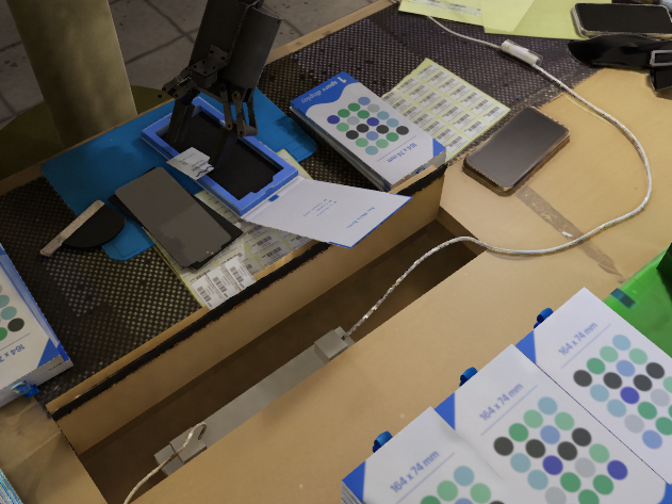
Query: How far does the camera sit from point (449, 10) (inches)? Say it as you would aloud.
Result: Fifty inches
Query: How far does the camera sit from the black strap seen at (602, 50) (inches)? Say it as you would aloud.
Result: Forty-seven inches
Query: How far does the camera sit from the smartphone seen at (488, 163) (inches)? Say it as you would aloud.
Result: Forty-two inches
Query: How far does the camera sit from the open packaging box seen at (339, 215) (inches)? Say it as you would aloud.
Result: Thirty-six inches
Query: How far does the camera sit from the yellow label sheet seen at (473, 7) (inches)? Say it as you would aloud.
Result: Fifty inches
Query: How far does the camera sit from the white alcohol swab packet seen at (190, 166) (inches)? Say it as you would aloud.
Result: Forty-one inches
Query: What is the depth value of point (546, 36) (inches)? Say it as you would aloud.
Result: Forty-nine inches
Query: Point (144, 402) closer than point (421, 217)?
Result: Yes
